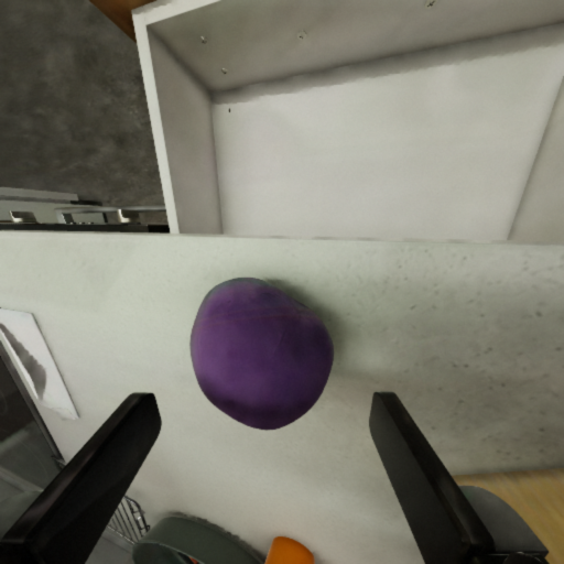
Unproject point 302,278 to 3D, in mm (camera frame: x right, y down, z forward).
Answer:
(13, -3, 123)

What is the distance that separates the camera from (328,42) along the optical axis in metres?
0.18

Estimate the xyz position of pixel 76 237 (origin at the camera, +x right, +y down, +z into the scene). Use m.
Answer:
(-0.183, -0.040, 0.167)

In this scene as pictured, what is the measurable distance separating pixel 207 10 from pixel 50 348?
39.3 cm

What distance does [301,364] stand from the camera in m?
0.09

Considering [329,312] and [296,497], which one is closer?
[329,312]

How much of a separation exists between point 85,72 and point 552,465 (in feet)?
6.50

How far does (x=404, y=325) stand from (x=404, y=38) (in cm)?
26.6

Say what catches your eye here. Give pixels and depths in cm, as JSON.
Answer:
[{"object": "purple toy", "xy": [255, 382], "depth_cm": 8.1}, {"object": "white paper", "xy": [39, 364], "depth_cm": 25.1}]

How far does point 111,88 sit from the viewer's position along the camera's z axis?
1.01 metres

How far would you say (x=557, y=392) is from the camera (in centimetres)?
10.4

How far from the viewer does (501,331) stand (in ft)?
0.34

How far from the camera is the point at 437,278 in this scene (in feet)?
0.34

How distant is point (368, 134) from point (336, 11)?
0.10 meters

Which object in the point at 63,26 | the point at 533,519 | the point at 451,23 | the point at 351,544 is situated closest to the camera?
the point at 533,519

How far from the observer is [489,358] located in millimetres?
108

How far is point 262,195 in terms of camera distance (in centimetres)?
27.0

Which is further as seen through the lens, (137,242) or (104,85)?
(104,85)
